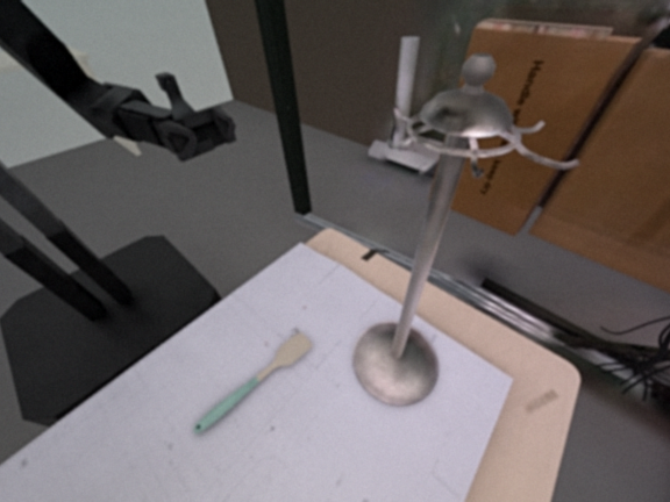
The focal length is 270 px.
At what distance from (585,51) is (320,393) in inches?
58.97

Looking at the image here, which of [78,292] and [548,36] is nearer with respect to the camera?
[78,292]

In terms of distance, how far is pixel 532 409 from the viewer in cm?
41.7

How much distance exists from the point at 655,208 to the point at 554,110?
0.61m

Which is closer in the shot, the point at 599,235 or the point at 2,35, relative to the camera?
the point at 2,35

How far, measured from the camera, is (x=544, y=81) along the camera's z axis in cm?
111.3

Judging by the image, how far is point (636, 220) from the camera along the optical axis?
1178mm

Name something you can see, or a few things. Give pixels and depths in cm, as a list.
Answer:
- green handled cream spatula (285, 351): 48.1 cm
- metal utensil stand (467, 110): 15.9 cm

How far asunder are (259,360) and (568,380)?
52.7cm

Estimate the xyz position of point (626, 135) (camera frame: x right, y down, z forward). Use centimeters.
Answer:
(119.3, -47.4, 105.6)

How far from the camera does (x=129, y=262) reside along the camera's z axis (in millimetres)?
1226

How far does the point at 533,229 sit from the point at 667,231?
1.654ft

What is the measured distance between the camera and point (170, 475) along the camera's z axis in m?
0.38

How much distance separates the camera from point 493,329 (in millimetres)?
513

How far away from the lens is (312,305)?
0.55 meters

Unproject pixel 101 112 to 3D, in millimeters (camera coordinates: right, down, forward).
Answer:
(-535, -321, 648)

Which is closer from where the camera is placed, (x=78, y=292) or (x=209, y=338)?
(x=209, y=338)

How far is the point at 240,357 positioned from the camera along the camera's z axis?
485 mm
